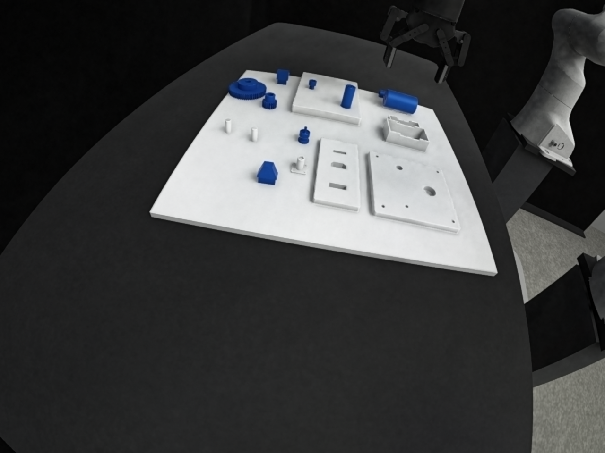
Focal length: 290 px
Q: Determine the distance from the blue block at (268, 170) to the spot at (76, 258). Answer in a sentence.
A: A straight line from the blue block at (268, 170) to the spot at (76, 258) would be 21.8 cm long.
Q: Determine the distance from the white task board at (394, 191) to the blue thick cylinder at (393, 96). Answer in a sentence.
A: A straight line from the white task board at (394, 191) to the blue thick cylinder at (393, 96) would be 23.5 cm long.
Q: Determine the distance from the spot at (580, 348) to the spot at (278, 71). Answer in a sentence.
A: A straight line from the spot at (580, 348) to the spot at (278, 71) would be 67.6 cm long.
